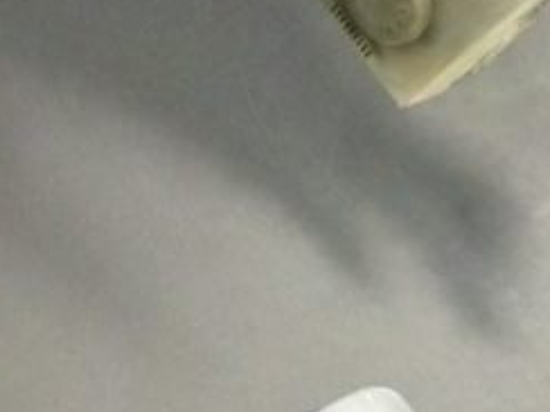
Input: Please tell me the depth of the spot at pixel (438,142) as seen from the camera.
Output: roughly 90.2cm
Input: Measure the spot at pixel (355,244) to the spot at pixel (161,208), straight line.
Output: roughly 13.3cm
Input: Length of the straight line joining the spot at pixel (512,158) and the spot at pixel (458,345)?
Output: roughly 11.0cm
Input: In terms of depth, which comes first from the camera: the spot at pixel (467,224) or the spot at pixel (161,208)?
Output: the spot at pixel (467,224)
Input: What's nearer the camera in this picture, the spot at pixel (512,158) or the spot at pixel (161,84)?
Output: the spot at pixel (512,158)
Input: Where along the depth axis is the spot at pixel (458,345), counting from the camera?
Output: roughly 94.9cm
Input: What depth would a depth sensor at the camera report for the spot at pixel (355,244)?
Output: roughly 97.1cm
